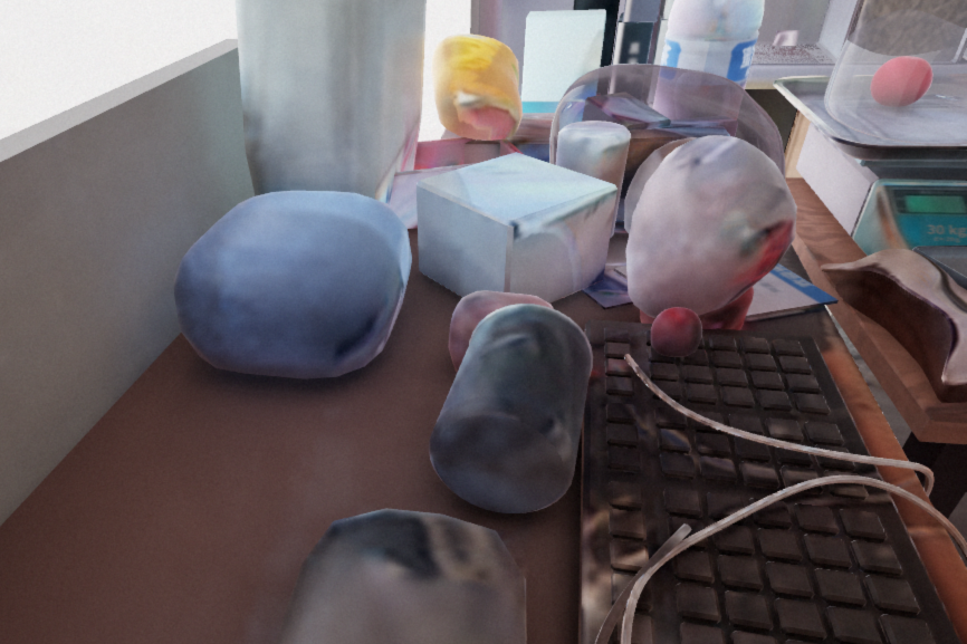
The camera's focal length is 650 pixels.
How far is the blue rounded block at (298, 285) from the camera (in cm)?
42.6
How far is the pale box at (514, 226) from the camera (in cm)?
49.8
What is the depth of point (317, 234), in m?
0.412
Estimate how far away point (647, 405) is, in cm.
37.2
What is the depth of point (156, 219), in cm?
47.8
